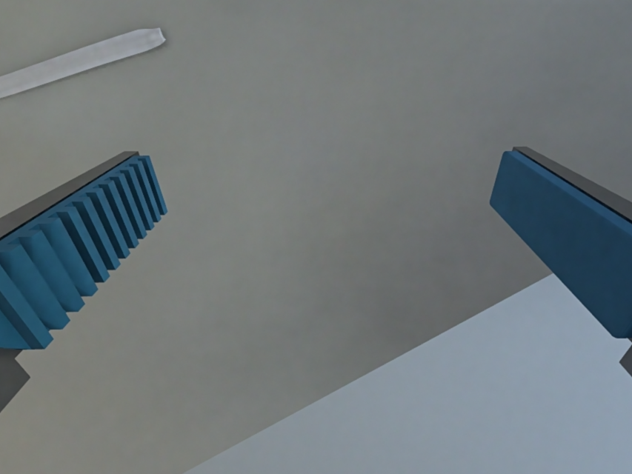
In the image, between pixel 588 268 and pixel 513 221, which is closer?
pixel 588 268

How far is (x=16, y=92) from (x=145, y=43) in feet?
0.30

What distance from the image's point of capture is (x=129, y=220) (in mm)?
76

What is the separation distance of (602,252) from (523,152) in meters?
0.04

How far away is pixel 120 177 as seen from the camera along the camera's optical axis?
7.3 cm

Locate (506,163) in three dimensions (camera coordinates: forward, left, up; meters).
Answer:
(0.079, -0.049, 0.019)

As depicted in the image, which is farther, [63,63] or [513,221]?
[63,63]

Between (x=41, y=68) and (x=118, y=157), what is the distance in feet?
0.56

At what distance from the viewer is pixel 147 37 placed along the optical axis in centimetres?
17.3

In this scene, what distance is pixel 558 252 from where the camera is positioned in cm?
6.0

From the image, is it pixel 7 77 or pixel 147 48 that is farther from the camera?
pixel 7 77

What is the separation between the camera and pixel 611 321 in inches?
1.91

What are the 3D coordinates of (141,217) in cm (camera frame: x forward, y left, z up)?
(8.2, 4.2, 0.5)

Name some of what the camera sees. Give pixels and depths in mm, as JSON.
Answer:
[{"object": "stray white stick", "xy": [24, 83], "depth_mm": 199}]

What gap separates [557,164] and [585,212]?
0.070 feet

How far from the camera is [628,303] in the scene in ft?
0.15

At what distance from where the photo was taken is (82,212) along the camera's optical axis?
0.06m

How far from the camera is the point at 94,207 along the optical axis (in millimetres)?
67
